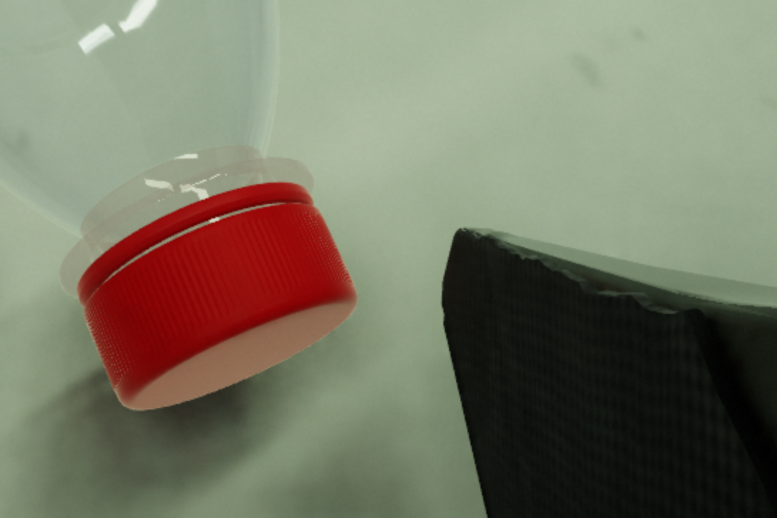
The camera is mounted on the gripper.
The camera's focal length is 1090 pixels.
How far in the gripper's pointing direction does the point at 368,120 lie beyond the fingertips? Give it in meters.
around 0.057 meters
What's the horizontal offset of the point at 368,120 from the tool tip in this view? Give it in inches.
right 1.0 inches
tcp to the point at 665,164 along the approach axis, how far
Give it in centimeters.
around 5.6 centimeters
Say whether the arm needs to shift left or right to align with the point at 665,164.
right
